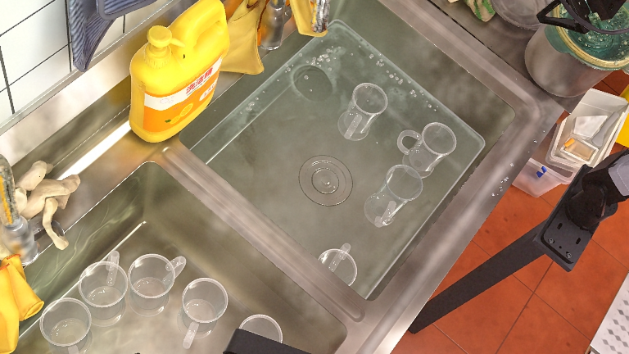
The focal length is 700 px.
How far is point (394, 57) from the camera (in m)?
1.435
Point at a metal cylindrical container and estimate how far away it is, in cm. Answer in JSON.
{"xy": [545, 71], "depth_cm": 131.2}
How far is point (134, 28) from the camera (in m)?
1.017
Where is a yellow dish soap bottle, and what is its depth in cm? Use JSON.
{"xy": [178, 56], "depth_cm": 96.3}
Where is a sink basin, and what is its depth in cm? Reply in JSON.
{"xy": [499, 116], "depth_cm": 136.2}
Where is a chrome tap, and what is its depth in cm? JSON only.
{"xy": [269, 24], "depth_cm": 118.3}
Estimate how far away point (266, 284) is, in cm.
114.6
